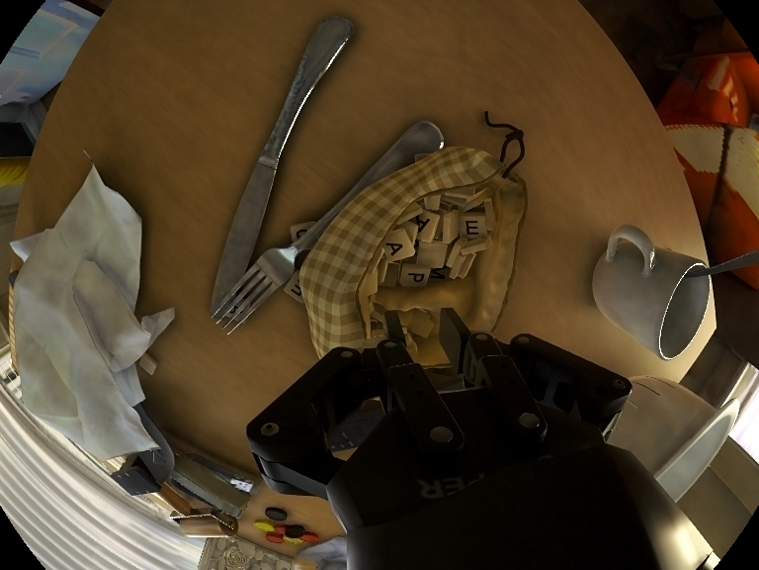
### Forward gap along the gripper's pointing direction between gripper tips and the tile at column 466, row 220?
About 3.3 cm, forward only.

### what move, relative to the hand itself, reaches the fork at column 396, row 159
To get to the fork at column 396, row 159: 0.7 cm left, 9.5 cm up and 5.4 cm forward.

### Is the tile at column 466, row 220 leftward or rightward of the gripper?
I'd say right.

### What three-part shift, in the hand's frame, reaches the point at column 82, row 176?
Head 30.2 cm left, 11.9 cm up and 6.2 cm forward.

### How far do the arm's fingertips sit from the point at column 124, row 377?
It measures 28.8 cm.

